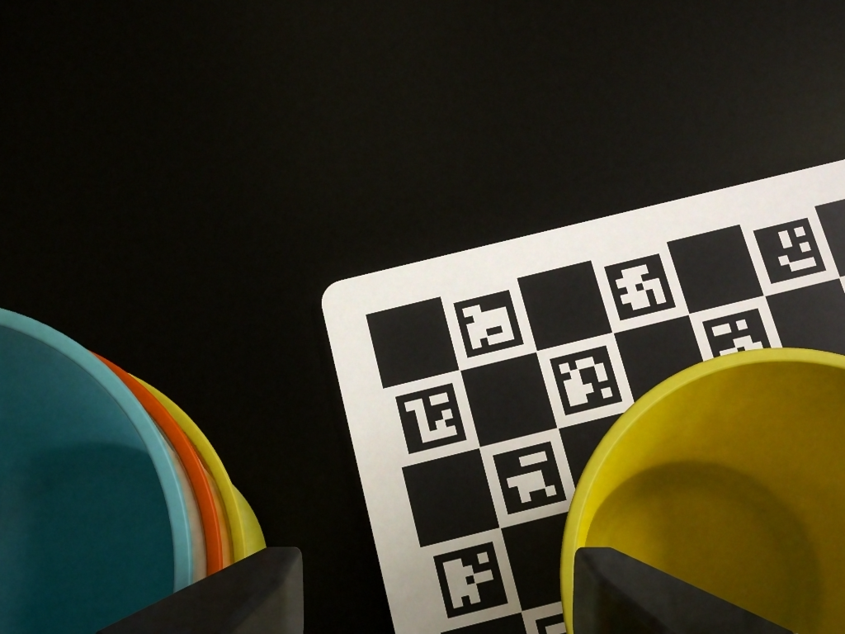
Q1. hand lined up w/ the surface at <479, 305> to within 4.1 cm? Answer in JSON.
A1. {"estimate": true}

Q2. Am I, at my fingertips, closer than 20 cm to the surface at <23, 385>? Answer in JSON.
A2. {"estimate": true}

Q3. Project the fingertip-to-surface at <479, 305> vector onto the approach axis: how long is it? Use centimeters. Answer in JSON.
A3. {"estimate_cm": 14.5}

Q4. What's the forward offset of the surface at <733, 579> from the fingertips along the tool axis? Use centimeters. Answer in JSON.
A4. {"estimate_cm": 11.3}

